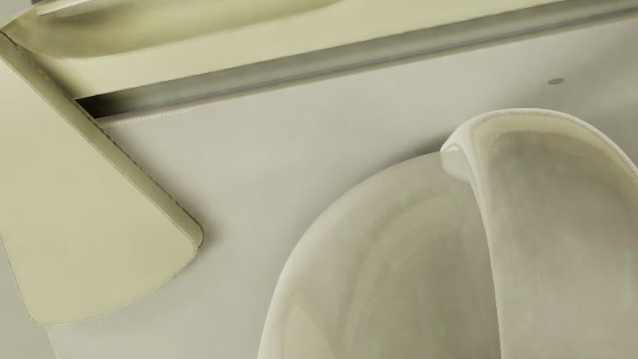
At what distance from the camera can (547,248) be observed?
0.13 m

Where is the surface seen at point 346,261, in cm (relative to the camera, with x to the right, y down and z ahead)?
(0.8, 2.4, 25.8)

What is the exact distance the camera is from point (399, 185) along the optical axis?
0.28 metres

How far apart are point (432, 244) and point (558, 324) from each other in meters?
0.12

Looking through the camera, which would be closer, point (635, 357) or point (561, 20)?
point (635, 357)

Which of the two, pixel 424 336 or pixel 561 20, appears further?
pixel 561 20

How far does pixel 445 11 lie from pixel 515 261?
19.2 centimetres

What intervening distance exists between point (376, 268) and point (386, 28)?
10.6 centimetres

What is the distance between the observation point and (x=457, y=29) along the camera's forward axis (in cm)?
32.2

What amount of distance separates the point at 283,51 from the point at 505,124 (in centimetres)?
15.6

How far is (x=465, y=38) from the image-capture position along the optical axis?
323 millimetres

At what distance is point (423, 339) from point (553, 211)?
7.7 cm

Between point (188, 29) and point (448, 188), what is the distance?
0.12 meters

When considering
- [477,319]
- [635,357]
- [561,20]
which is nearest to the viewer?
[635,357]

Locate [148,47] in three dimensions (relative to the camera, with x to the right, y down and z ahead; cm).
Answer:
(-6.1, -4.7, 32.4)

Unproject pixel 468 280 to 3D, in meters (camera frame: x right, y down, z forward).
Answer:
(0.038, 0.025, 0.221)

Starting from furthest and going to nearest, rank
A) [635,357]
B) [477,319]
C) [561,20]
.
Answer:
[561,20]
[477,319]
[635,357]

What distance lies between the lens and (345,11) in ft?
1.03

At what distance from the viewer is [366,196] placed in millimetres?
290

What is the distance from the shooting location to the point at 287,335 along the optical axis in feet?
0.84

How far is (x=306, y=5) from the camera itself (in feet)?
1.07

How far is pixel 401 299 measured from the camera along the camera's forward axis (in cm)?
22.4
